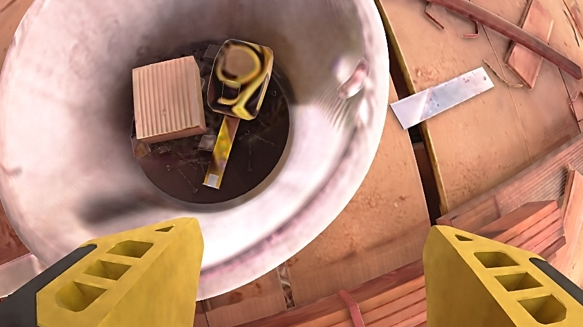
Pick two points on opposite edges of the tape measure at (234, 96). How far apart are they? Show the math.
Physical span ~ 15.2 cm
Endpoints: (213, 187), (248, 42)
Apparent span = sqrt((248 - 213)**2 + (187 - 42)**2) = 149 px
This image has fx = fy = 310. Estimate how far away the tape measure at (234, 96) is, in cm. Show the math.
Distance from the camera = focal length * physical span / apparent span = 310 * 15.2 / 149 = 31.6 cm
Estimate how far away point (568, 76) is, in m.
0.457
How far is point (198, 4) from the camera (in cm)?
28.1
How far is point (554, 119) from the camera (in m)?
0.431
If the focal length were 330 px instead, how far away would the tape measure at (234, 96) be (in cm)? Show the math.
Distance from the camera = focal length * physical span / apparent span = 330 * 15.2 / 149 = 33.7 cm
